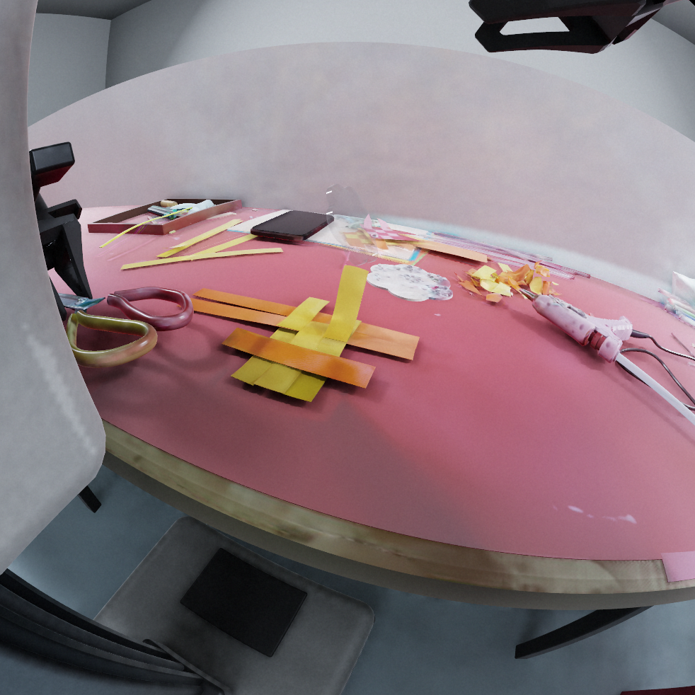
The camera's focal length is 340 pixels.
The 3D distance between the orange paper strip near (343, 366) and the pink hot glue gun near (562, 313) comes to 0.232 m.
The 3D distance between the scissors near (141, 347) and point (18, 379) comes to 0.130 m.
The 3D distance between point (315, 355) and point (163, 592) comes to 0.611 m.
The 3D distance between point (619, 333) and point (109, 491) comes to 1.230 m.
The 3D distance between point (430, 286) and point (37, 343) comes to 0.349 m.
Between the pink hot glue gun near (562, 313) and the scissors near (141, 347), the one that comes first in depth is the scissors.
